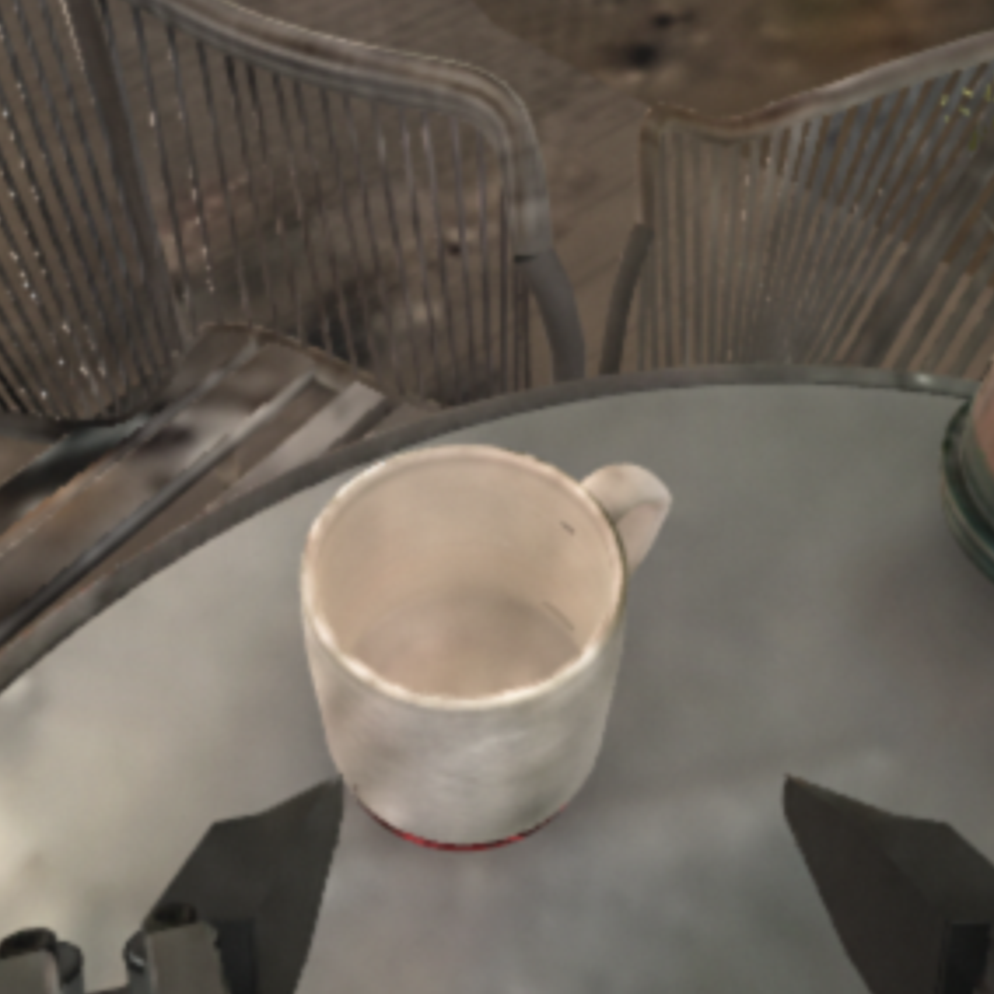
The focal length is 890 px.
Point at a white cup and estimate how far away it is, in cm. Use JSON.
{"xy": [421, 593], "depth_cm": 31.4}
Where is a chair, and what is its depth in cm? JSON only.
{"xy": [134, 456], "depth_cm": 73.2}
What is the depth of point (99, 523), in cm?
69.7
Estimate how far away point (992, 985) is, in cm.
9.3
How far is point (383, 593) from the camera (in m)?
0.30
